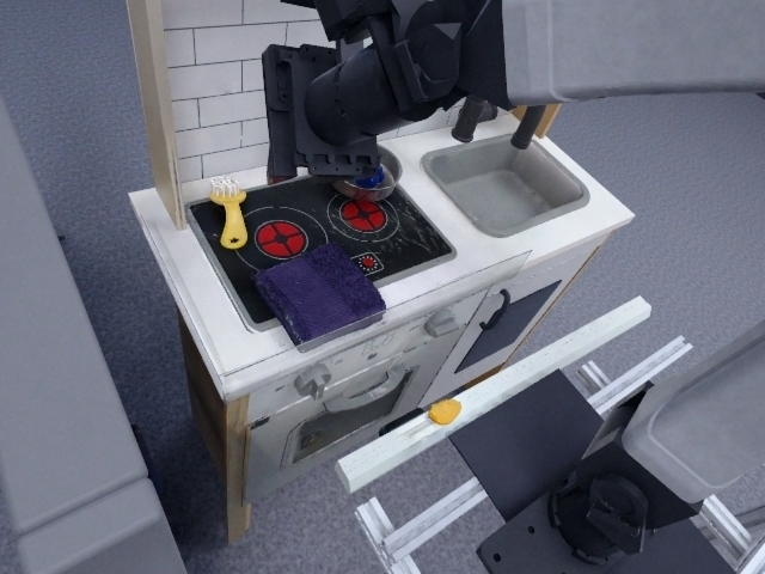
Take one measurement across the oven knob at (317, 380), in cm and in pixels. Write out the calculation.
True span ≈ 4.0 cm
Opposite edges: (298, 392), (330, 373)
Span in the image = √((330 - 298)² + (392 - 373)²) = 37 px
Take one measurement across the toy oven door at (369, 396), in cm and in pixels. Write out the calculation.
True span ≈ 33.9 cm
Opposite edges: (242, 467), (449, 352)
Span in the image = √((449 - 242)² + (467 - 352)²) = 237 px
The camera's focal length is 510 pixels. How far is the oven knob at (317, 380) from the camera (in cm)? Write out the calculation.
Distance from the camera = focal length · true span / span in the image = 510 · 4.0 / 37 = 55.1 cm
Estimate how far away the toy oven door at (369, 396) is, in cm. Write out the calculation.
Distance from the camera = focal length · true span / span in the image = 510 · 33.9 / 237 = 72.9 cm
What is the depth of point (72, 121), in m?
1.56
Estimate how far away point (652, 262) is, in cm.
176.7
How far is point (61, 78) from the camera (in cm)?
167.5
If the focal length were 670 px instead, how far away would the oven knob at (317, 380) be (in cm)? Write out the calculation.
Distance from the camera = focal length · true span / span in the image = 670 · 4.0 / 37 = 72.4 cm
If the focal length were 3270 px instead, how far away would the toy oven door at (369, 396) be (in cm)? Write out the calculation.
Distance from the camera = focal length · true span / span in the image = 3270 · 33.9 / 237 = 467.7 cm
